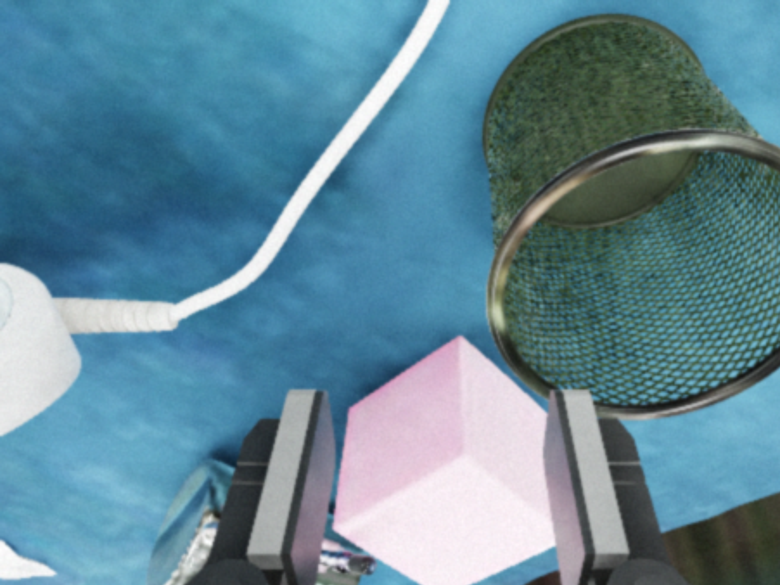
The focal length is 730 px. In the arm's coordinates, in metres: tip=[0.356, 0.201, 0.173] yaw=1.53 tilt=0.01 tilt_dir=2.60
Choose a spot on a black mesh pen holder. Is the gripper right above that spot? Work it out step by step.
Black mesh pen holder: at (614, 156)
Going straight down, the gripper lands at: (438, 120)
Offset right in the picture ≈ 0.038 m
Offset up in the picture ≈ 0.035 m (as if seen from straight overhead; perspective puts the point's pixel below the landing spot)
Picture right, in the arm's axes = (cos(yaw), sin(yaw)) = (cos(1.53), sin(1.53)) = (0.041, 0.999)
Picture up, in the arm's axes = (-sin(yaw), cos(yaw)) = (-0.999, 0.041)
Move = offset right * picture right + offset up * picture up = 0.038 * (0.041, 0.999) + 0.035 * (-0.999, 0.041) = (-0.033, 0.039) m
Goal = tip + move = (0.356, 0.201) + (-0.033, 0.039) = (0.323, 0.240) m
Distance to move = sqrt((-0.033)^2 + 0.039^2) = 0.051 m
Lined up (within 0.02 m)? 0.051 >= 0.02, so no
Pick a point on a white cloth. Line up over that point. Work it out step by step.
White cloth: at (7, 565)
Going straight down, the gripper lands at: (438, 120)
Offset right in the picture ≈ -0.250 m
Offset up in the picture ≈ -0.267 m
Picture right, in the arm's axes = (cos(yaw), sin(yaw)) = (cos(1.53), sin(1.53)) = (0.041, 0.999)
Picture up, in the arm's axes = (-sin(yaw), cos(yaw)) = (-0.999, 0.041)
Move = offset right * picture right + offset up * picture up = -0.250 * (0.041, 0.999) + (-0.267) * (-0.999, 0.041) = (0.256, -0.261) m
Goal = tip + move = (0.356, 0.201) + (0.256, -0.261) = (0.612, -0.060) m
Distance to move = sqrt(0.256^2 + (-0.261)^2) = 0.366 m
Lined up before the move (within 0.02 m)? 0.366 >= 0.02, so no
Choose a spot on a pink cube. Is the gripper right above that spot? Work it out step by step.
Pink cube: at (460, 454)
Going straight down, the gripper lands at: (438, 120)
Offset right in the picture ≈ 0.008 m
Offset up in the picture ≈ -0.100 m
Picture right, in the arm's axes = (cos(yaw), sin(yaw)) = (cos(1.53), sin(1.53)) = (0.041, 0.999)
Picture up, in the arm's axes = (-sin(yaw), cos(yaw)) = (-0.999, 0.041)
Move = offset right * picture right + offset up * picture up = 0.008 * (0.041, 0.999) + (-0.100) * (-0.999, 0.041) = (0.100, 0.004) m
Goal = tip + move = (0.356, 0.201) + (0.100, 0.004) = (0.456, 0.205) m
Distance to move = sqrt(0.100^2 + 0.004^2) = 0.100 m
Lined up (within 0.02 m)? 0.100 >= 0.02, so no
